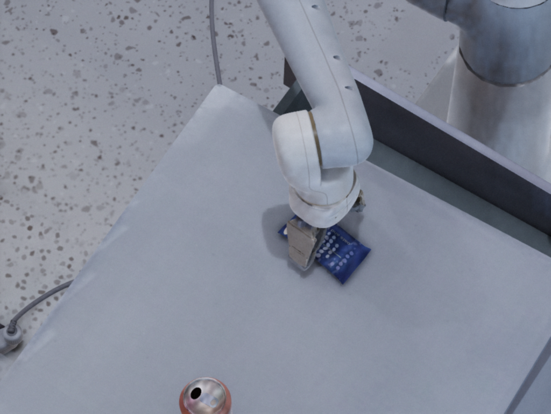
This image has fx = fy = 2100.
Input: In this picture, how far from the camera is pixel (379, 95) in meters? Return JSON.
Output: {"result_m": 3.15}
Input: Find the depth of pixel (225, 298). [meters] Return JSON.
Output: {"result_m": 2.88}
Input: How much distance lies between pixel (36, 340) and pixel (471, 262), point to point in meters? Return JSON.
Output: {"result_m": 0.61}
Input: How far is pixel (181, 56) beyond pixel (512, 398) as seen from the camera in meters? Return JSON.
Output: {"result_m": 1.26}
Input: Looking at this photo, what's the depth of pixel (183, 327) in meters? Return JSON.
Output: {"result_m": 2.86}
